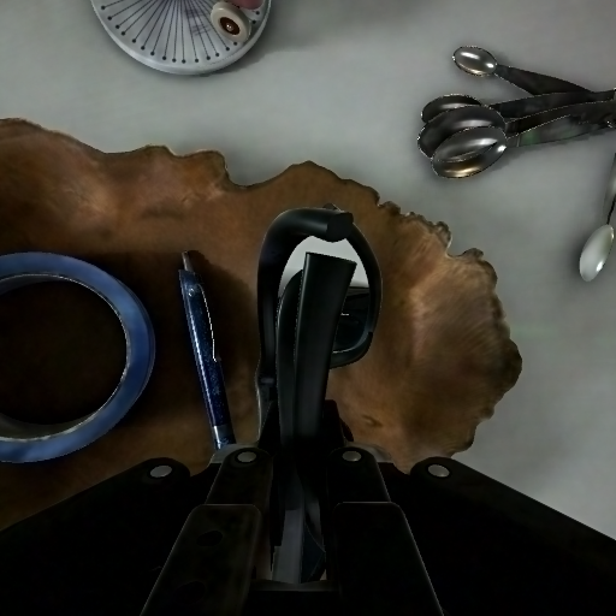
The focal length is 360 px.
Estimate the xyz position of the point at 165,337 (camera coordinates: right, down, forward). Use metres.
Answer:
(-0.079, 0.016, 0.201)

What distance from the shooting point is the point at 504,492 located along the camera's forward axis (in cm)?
7.1

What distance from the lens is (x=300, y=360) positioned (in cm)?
8.6

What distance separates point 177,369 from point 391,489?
0.502 feet

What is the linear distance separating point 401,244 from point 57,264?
162 millimetres

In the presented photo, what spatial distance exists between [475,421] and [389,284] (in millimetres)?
78

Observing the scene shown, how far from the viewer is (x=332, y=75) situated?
22.4 centimetres

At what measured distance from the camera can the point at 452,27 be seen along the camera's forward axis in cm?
23.2

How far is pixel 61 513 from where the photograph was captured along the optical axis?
0.216 ft

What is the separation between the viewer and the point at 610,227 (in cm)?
21.8

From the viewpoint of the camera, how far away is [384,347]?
194 millimetres

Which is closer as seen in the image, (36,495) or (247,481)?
(247,481)

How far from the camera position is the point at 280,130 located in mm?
220

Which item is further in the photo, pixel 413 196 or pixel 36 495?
pixel 413 196

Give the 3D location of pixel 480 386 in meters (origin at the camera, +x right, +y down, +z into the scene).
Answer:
(0.085, 0.039, 0.178)

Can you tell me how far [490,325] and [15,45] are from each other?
0.30 metres

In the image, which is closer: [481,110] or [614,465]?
[481,110]

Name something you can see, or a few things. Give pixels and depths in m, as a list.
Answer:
- red toy wagon [225,11]: 0.189 m
- pen [208,345]: 0.183 m
- spoons [478,142]: 0.224 m
